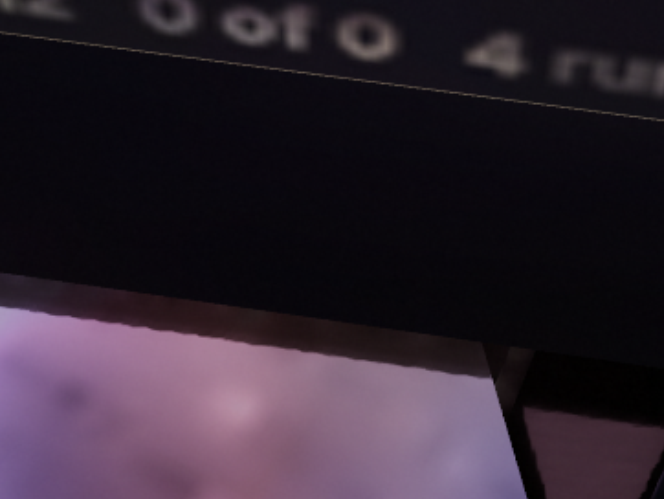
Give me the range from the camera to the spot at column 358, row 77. around 3.2in
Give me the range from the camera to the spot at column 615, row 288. around 3.6in
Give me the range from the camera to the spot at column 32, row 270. around 4.0in
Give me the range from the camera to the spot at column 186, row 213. around 3.7in
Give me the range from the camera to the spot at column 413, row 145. around 3.4in
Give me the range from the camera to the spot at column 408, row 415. around 5.5in
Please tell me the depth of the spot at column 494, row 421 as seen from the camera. around 5.5in
